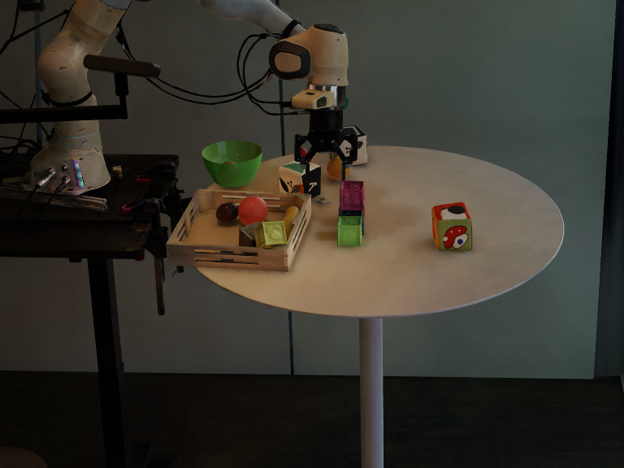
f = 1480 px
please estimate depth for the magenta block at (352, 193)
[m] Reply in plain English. The distance from the camera to the magenta block at (352, 193) is 3.45m.
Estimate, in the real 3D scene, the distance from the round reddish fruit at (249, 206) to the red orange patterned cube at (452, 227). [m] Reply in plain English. The distance separating the round reddish fruit at (249, 206) and the red orange patterned cube at (452, 227) is roughly 0.48m.
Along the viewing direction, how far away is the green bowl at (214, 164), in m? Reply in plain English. By my estimate, the green bowl at (214, 164) is 3.67m from the camera.
